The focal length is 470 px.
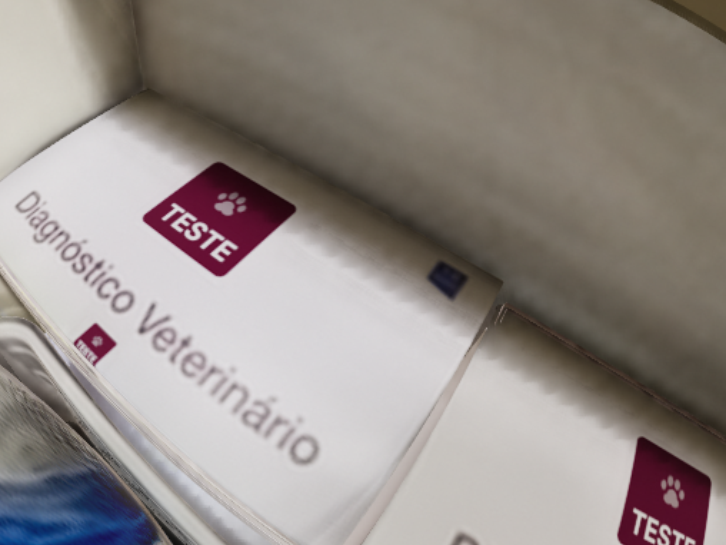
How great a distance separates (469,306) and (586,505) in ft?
0.216

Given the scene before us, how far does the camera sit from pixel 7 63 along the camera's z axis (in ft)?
0.372

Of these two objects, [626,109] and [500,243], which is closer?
[626,109]

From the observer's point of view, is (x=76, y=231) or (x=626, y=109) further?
(x=76, y=231)

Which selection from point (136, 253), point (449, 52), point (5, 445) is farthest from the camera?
point (136, 253)

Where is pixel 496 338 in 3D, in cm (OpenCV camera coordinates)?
(4.0, 2.0, 13.5)

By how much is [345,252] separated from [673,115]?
97 mm

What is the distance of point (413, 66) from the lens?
109 millimetres

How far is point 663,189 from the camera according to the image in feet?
0.307

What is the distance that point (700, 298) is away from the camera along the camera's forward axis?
0.343ft

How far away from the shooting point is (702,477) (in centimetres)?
11.4

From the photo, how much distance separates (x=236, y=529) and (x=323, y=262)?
120 mm

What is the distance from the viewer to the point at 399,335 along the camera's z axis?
0.125 meters

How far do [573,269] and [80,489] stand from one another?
0.139m

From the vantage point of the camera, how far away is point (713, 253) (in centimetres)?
9.5

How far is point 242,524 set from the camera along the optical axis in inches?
6.67

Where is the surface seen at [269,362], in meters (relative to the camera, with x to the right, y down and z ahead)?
(-0.023, 0.023, 0.114)
